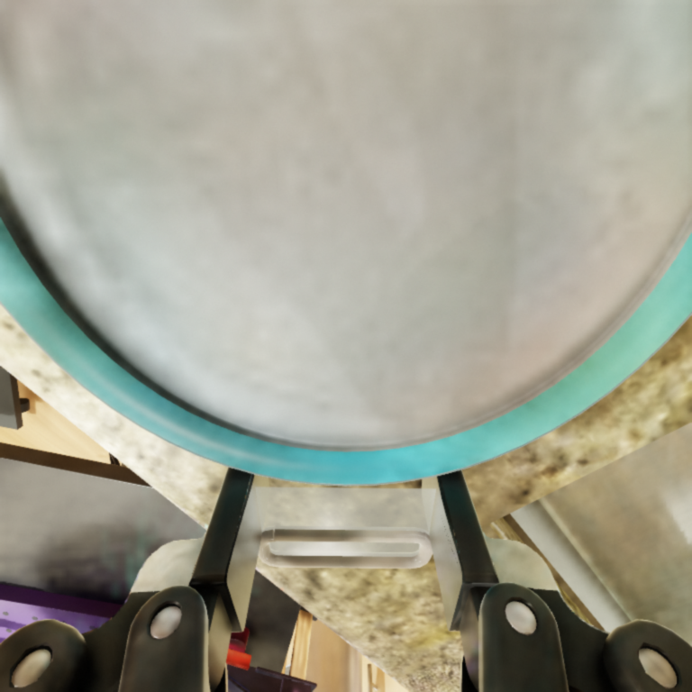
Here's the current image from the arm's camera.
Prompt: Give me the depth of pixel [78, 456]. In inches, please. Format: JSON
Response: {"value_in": 47.3}

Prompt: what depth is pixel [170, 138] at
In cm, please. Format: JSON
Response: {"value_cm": 6.2}

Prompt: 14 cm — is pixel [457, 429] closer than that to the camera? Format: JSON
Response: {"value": true}

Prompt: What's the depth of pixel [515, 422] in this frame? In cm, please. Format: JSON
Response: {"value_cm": 8.0}

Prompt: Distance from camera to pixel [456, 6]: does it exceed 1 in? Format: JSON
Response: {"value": true}

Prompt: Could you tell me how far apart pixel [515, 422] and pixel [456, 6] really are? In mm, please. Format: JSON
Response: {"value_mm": 76}

